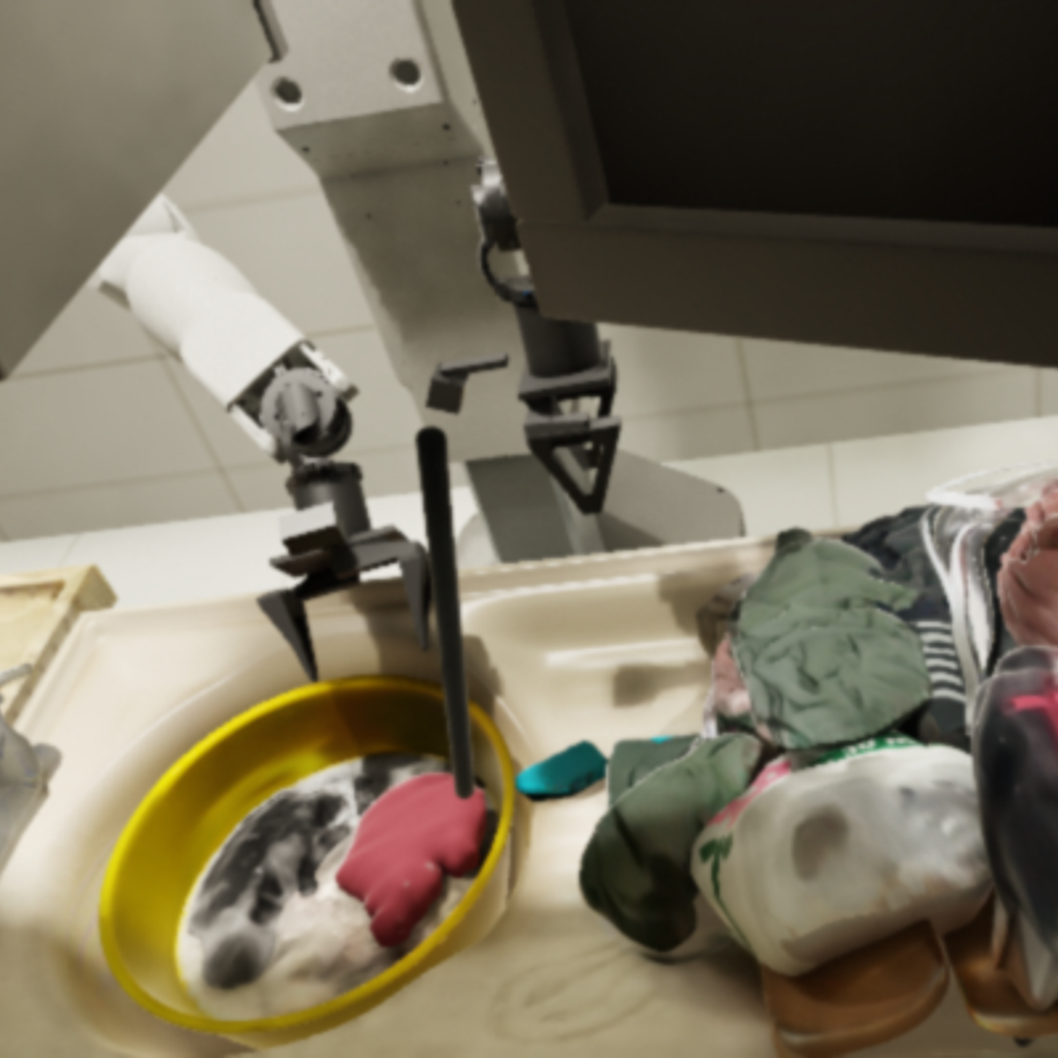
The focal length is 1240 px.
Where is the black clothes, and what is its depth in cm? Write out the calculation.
Pixel: (226, 900)
Edge pixels: (201, 971), (323, 785)
Apparent size = √((323 - 201)² + (971 - 785)²) = 222 px
Real size ≈ 18.2 cm
Depth = focal length × real size / apparent size = 1240 × 18.2 / 222 = 101.7 cm
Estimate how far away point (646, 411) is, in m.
2.641
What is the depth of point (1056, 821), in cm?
61.6
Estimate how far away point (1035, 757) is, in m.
0.634
